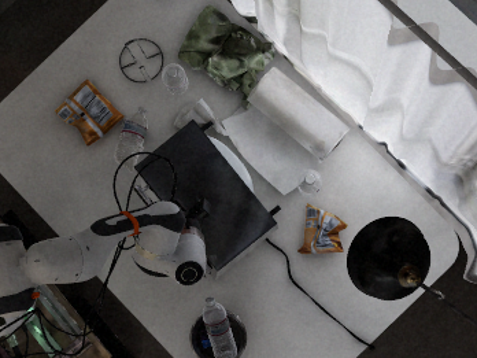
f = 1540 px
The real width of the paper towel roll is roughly 0.3 metres.
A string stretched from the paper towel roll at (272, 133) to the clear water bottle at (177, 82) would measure 0.3 metres.
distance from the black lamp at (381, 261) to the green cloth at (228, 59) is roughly 0.9 metres
